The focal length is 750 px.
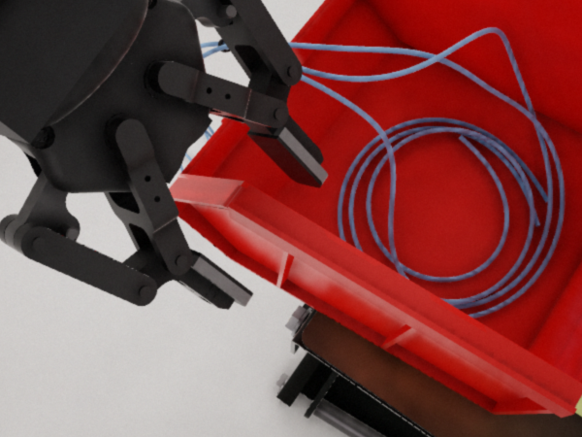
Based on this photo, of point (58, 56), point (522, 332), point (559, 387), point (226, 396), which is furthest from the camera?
point (226, 396)

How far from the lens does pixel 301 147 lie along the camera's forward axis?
12.89 inches

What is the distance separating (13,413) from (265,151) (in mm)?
511

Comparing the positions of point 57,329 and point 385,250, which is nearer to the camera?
point 385,250

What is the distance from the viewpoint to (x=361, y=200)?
473 millimetres

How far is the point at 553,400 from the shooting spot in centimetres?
30.2

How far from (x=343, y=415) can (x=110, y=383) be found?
23.1 centimetres

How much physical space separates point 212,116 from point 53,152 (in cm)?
57.6

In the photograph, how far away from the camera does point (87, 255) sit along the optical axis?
0.271m

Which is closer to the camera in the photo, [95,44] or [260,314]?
[95,44]

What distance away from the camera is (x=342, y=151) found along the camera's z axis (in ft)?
1.589

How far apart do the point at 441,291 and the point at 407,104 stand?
12.9 centimetres

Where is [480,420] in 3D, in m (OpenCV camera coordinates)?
(0.109, 0.116, 0.430)

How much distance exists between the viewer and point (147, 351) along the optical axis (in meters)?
0.744

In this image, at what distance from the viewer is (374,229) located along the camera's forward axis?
0.462 metres

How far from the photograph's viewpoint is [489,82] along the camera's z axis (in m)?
0.500

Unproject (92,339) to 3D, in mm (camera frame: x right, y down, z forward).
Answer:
(-199, 121, 747)
